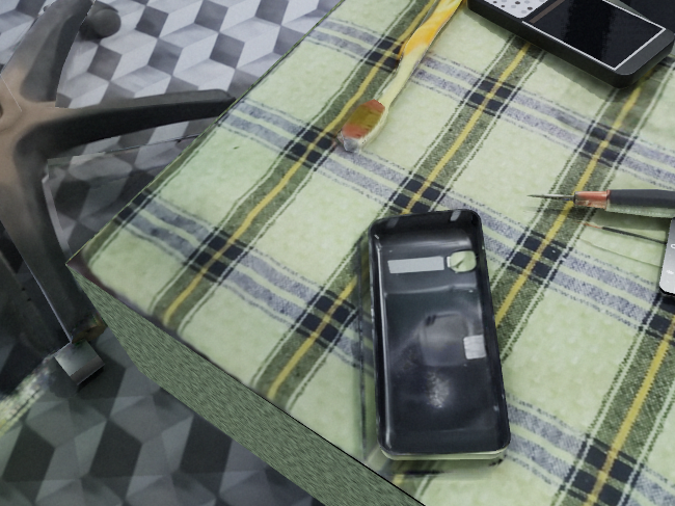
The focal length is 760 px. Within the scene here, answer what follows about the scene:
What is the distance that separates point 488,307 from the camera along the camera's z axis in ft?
1.137

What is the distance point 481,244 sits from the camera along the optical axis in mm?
366

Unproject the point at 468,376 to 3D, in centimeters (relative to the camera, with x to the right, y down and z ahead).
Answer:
(5.7, 5.4, 33.5)

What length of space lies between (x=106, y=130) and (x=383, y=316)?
81.3 cm

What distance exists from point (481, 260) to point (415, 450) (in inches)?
3.89

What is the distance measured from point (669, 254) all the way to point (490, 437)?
12.6cm

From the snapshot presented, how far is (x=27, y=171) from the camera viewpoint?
3.321 ft

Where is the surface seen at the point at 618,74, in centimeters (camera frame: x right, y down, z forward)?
(15.4, -9.8, 42.2)

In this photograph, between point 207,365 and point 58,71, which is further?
point 58,71

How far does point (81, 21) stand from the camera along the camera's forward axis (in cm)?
124.3

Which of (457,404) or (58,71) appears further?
(58,71)

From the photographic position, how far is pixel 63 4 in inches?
49.54

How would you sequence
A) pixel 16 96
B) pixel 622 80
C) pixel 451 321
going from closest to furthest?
pixel 451 321 → pixel 622 80 → pixel 16 96

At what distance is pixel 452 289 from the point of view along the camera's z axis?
14.27 inches

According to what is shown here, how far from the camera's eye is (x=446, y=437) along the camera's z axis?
31.9 centimetres

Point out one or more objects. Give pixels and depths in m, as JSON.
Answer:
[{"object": "screwdriver", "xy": [671, 200], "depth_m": 0.369}, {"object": "black phone back cover", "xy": [436, 337], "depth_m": 0.349}]

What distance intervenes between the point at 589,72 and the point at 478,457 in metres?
0.241

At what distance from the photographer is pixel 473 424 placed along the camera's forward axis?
0.321 meters
